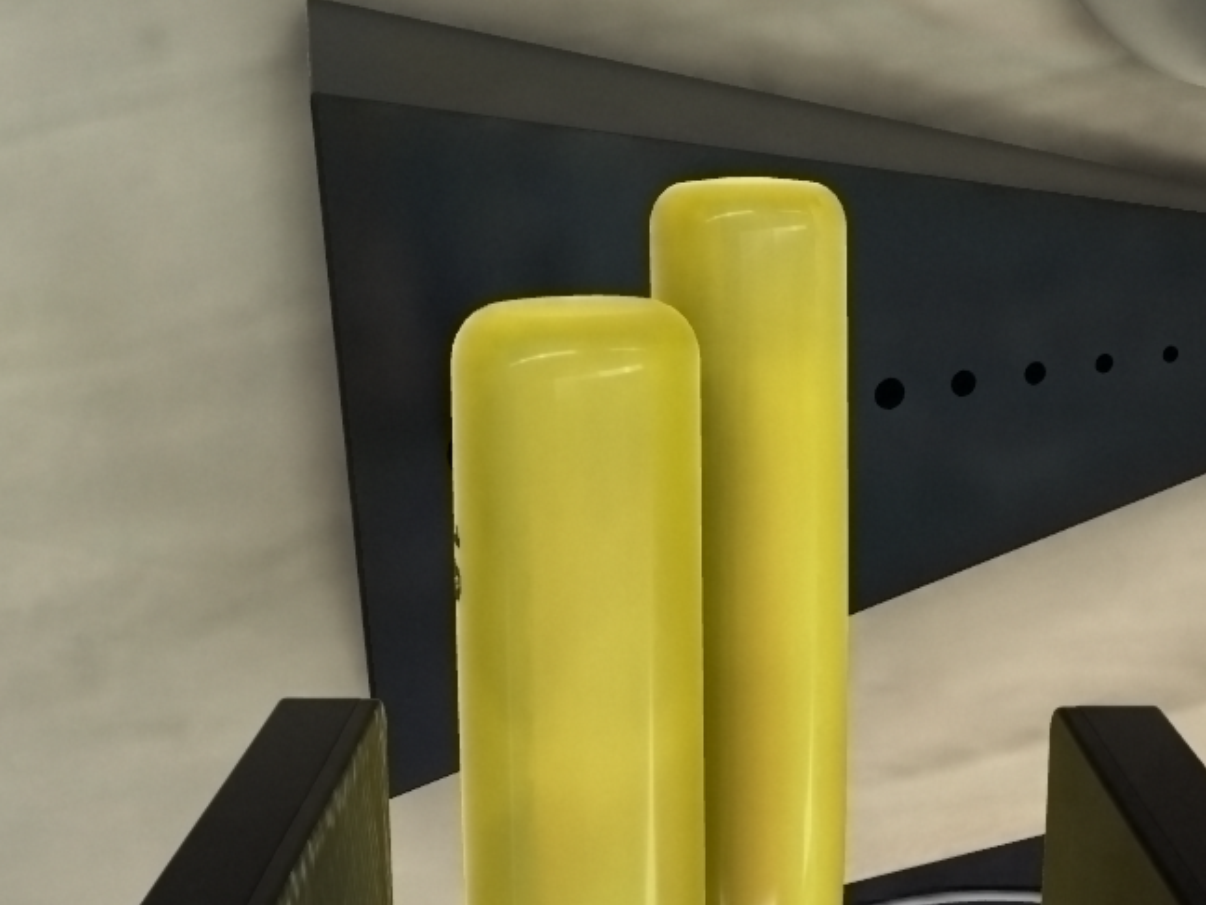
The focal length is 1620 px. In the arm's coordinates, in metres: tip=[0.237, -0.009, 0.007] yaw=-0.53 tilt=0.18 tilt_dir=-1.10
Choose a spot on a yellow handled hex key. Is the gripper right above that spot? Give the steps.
Yellow handled hex key: at (570, 866)
Going straight down, the gripper lands at: (686, 738)
Error right in the picture ≈ -0.009 m
Error up in the picture ≈ -0.008 m
Picture right, in the arm's axes = (cos(yaw), sin(yaw)) = (cos(-0.53), sin(-0.53)) = (0.863, -0.506)
Picture up, in the arm's axes = (-sin(yaw), cos(yaw)) = (0.506, 0.863)
Move = error right × picture right + error up × picture up = -0.009 × (0.863, -0.506) + (-0.008) × (0.506, 0.863) = (-0.012, -0.002) m
Target = tip + move = (0.237, -0.009) + (-0.012, -0.002) = (0.225, -0.011) m
Distance to move = √((-0.012)² + (-0.002)²) = 0.012 m
Lined up (within 0.02 m)? 0.012 < 0.02, so yes
